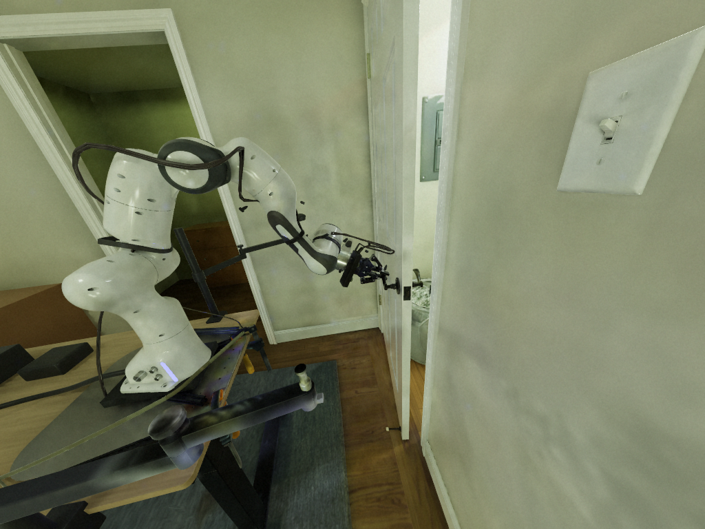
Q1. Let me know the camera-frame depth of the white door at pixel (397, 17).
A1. The distance from the camera to the white door at pixel (397, 17) is 484 millimetres.

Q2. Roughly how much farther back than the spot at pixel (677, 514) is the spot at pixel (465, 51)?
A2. Depth-wise, the spot at pixel (465, 51) exceeds the spot at pixel (677, 514) by 203 millimetres.

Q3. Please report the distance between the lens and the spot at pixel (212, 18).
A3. From the viewpoint of this photo, the spot at pixel (212, 18) is 1017 millimetres away.

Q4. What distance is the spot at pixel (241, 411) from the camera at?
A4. Looking through the camera, the spot at pixel (241, 411) is about 231 millimetres away.

